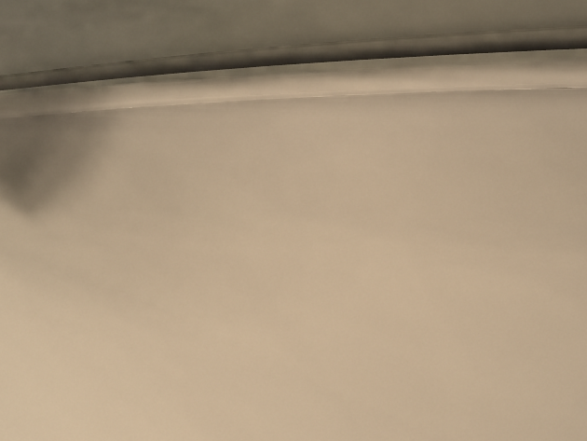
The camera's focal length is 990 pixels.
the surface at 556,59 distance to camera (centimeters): 11.9
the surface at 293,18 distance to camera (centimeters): 15.0
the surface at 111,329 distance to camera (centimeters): 20.3
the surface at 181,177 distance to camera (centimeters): 16.4
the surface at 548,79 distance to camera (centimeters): 12.1
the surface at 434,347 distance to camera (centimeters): 16.0
